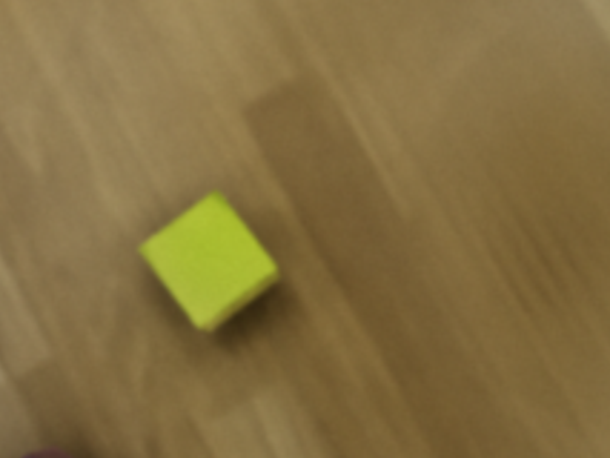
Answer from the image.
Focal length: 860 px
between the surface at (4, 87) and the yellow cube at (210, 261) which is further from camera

the surface at (4, 87)

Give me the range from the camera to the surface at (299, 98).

254 millimetres

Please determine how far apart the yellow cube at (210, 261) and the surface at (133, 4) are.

90 millimetres

